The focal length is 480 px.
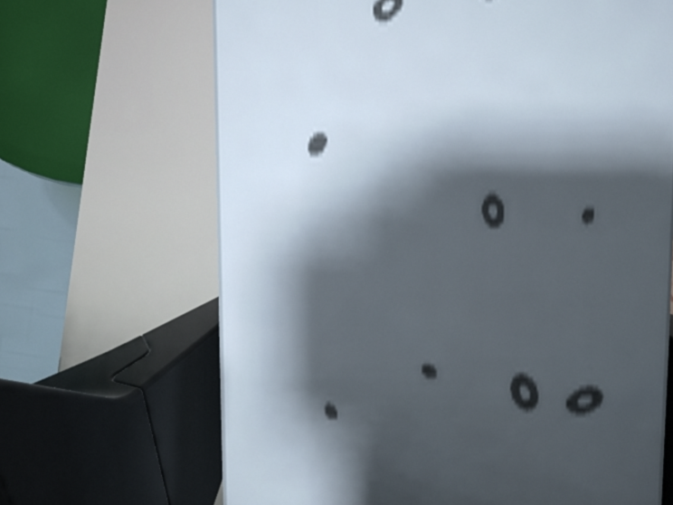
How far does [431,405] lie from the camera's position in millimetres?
70

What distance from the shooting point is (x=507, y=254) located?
0.068 meters

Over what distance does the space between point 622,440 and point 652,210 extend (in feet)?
0.114

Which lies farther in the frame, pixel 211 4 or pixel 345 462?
pixel 211 4

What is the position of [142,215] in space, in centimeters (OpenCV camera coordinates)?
(-9.9, -1.9, 25.6)

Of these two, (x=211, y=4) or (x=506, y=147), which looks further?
(x=211, y=4)

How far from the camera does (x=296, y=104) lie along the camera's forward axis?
0.226 ft

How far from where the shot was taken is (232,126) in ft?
0.228

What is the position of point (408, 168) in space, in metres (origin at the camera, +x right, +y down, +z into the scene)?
(0.010, -0.012, 0.069)

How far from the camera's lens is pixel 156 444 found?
65mm

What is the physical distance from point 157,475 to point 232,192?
1.56 inches

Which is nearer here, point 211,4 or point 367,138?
point 367,138

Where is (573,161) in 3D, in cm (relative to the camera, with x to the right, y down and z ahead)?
(3.4, -1.3, 6.8)

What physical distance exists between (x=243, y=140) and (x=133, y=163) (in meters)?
0.208

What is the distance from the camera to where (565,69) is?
0.220ft

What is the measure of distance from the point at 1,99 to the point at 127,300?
48.0 centimetres

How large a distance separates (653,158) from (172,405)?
0.254 feet

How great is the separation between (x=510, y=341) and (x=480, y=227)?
0.017 metres

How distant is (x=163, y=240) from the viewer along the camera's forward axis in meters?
0.255

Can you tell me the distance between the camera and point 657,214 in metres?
0.067

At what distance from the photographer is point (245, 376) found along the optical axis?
7.1 centimetres
